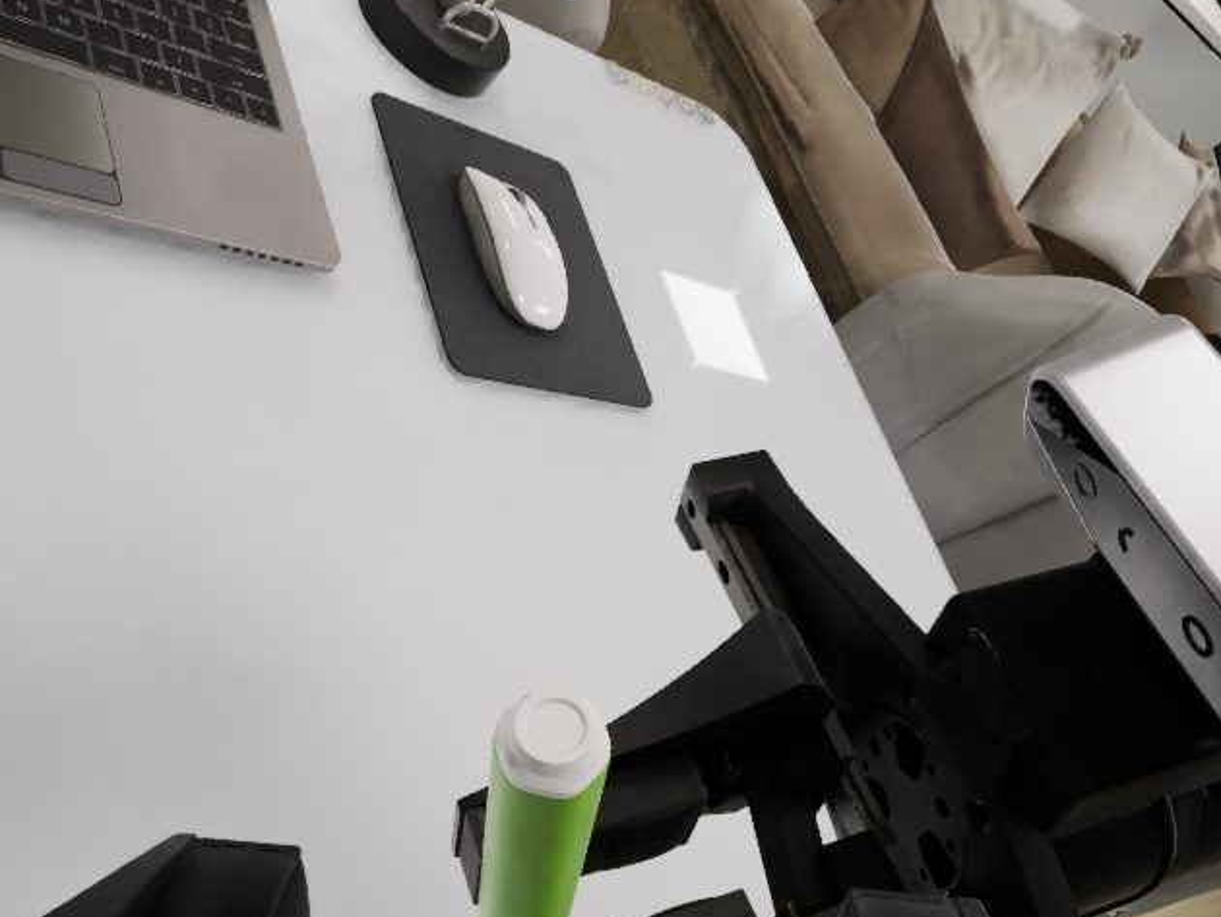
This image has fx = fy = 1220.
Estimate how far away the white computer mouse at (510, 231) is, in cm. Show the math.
Real span ≈ 10.0 cm
Edge pixels: (487, 174), (549, 329)
Apparent span = √((549 − 487)² + (329 − 174)²) = 167 px
Depth = focal length × real span / apparent span = 1220 × 10.0 / 167 = 73.1 cm
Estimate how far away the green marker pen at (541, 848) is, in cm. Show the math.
Real span ≈ 1.4 cm
Edge pixels: (484, 843), (587, 852)
Apparent span = √((587 − 484)² + (852 − 843)²) = 103 px
Depth = focal length × real span / apparent span = 1220 × 1.4 / 103 = 16.6 cm
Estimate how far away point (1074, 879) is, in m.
0.21
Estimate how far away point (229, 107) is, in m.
0.60
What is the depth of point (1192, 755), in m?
0.20
